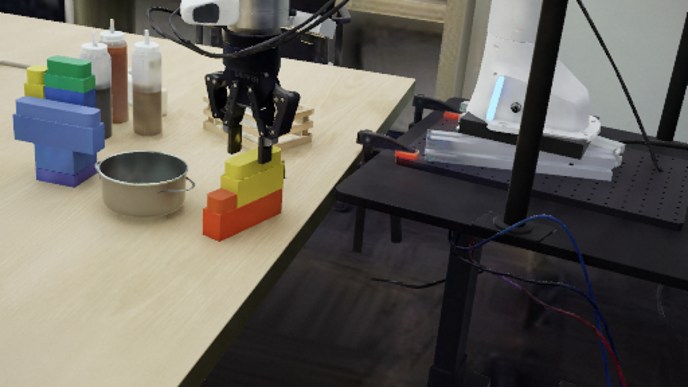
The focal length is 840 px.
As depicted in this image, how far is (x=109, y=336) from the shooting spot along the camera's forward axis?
871 millimetres

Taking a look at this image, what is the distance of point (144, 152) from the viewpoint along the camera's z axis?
1.197 meters

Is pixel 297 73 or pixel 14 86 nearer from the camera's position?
pixel 14 86

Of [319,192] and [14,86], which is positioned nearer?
[319,192]

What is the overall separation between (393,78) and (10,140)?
0.841 m

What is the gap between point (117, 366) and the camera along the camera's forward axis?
2.710ft

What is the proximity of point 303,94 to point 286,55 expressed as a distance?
1035 mm

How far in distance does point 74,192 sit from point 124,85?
1.003 ft

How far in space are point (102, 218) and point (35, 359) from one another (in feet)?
1.052

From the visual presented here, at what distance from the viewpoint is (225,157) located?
135.0cm

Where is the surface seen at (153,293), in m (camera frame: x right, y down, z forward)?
(-0.217, 0.114, 0.955)

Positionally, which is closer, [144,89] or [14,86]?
[144,89]

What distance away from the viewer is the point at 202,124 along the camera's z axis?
1.486 m

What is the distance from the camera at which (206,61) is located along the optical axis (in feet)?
6.097

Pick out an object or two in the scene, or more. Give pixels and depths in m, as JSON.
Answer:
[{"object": "yellow toy block", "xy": [253, 183], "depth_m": 1.103}, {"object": "green toy", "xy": [77, 75], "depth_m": 1.166}, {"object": "sauce bottle", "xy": [152, 109], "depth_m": 1.386}, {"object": "metal pot", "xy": [159, 190], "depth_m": 1.106}, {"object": "long blue toy block", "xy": [54, 128], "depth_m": 1.167}]

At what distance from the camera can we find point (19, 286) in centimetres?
94.4

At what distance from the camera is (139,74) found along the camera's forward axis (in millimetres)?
1359

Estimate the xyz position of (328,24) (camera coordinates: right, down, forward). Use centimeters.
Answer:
(-2.0, -21.6, 107.2)
